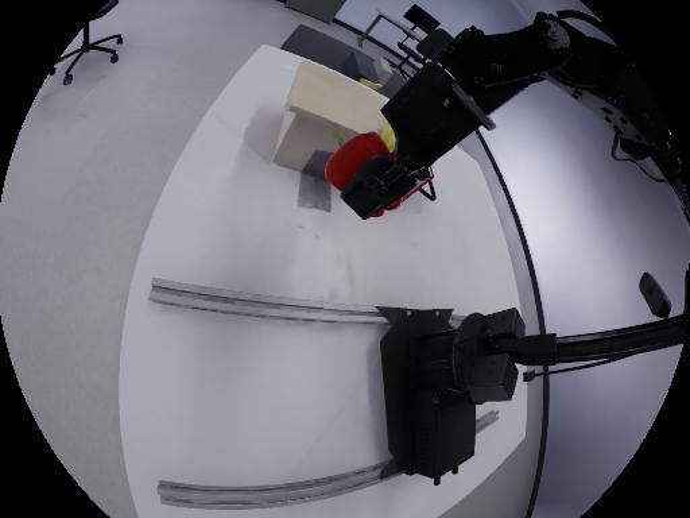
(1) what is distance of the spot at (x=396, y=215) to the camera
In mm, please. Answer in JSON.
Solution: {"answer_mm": 409}
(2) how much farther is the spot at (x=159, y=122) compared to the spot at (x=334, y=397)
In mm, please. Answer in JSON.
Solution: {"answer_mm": 650}
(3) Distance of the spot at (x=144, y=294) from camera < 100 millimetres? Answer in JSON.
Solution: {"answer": false}
